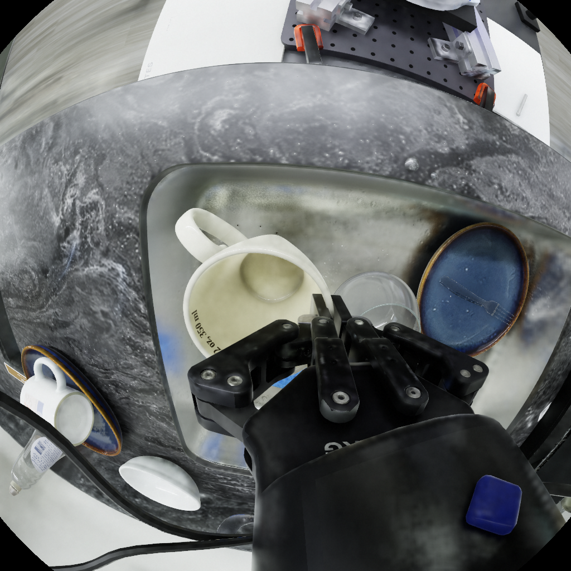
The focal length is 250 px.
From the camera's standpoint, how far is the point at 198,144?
16.4 cm

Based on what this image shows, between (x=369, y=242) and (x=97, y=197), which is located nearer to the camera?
(x=97, y=197)

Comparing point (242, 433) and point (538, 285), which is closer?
point (242, 433)

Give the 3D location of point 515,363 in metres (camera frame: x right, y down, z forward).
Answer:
(0.394, 0.133, 0.292)

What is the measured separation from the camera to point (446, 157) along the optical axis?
0.152 metres

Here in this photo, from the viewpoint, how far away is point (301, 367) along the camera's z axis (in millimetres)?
159

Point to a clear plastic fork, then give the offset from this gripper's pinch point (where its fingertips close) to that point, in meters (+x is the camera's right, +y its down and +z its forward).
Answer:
[488,306], offset (0.298, 0.019, 0.141)

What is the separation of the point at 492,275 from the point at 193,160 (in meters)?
0.416

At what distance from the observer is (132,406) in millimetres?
267

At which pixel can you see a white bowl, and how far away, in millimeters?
[142,476], 305 millimeters

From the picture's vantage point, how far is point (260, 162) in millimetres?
167

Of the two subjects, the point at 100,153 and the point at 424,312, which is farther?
the point at 424,312

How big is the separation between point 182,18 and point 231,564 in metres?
0.840

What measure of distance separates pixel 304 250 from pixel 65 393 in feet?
1.225

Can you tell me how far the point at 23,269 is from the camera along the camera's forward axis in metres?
0.214

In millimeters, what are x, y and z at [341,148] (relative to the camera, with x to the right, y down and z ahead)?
(40, -97, 159)

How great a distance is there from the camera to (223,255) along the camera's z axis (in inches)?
5.29

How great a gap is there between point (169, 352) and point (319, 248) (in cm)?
22.8

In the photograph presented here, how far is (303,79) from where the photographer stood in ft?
0.467
